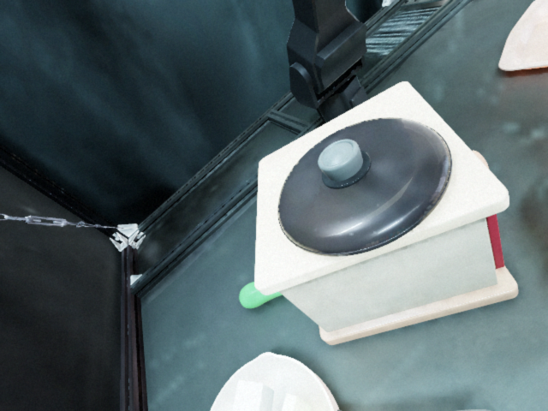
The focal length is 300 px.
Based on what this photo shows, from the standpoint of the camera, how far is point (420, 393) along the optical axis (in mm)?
202

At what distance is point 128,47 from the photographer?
0.495 metres

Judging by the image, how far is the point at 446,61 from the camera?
16.46 inches

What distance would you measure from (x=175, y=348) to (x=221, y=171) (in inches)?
13.40

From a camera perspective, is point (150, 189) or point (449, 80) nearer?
point (449, 80)

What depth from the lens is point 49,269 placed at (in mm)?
393

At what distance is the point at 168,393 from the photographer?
1.046 ft

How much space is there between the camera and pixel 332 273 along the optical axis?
19.1 centimetres

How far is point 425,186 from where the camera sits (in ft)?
0.515

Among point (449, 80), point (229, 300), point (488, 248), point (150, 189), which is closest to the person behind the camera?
point (488, 248)

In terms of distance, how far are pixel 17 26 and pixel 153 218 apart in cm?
34.7

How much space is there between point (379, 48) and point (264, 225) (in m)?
0.494

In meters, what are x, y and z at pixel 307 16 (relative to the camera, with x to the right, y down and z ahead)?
(0.032, -0.180, 0.285)

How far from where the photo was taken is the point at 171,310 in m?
0.405

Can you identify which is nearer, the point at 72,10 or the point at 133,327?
the point at 133,327

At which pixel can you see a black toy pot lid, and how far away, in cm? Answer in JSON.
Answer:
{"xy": [373, 178], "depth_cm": 17.6}

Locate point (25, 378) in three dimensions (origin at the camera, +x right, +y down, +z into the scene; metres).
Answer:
(-0.224, 0.156, 0.270)
